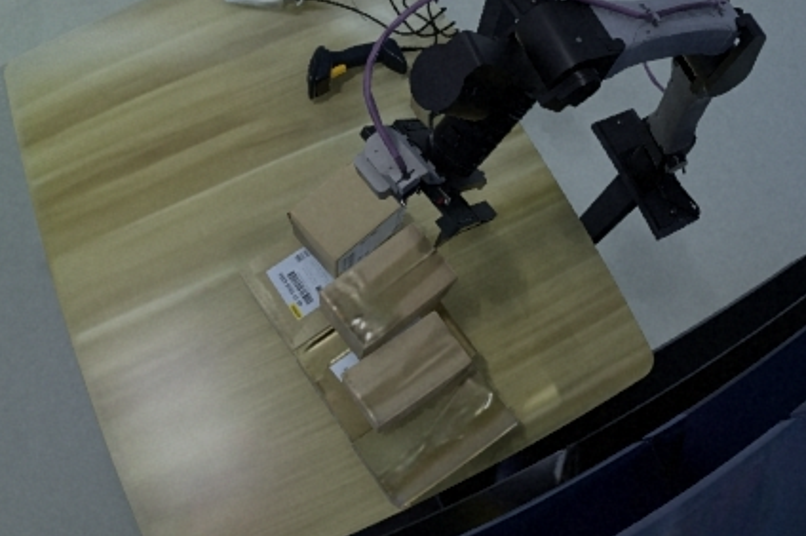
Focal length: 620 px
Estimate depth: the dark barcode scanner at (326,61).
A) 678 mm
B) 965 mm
B
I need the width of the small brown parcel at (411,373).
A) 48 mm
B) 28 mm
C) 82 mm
C
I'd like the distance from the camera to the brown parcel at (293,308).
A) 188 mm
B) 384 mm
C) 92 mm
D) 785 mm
D
